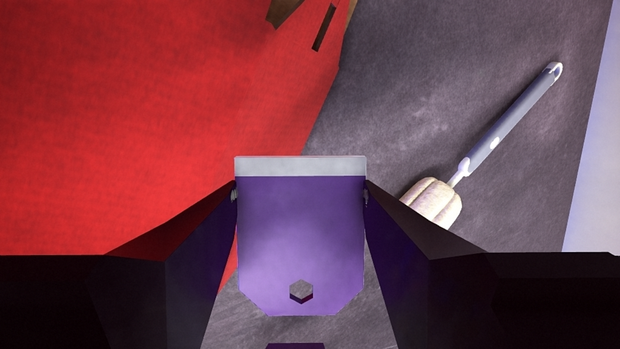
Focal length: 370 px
The gap from the gripper tips to the brush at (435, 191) is around 24.9cm.
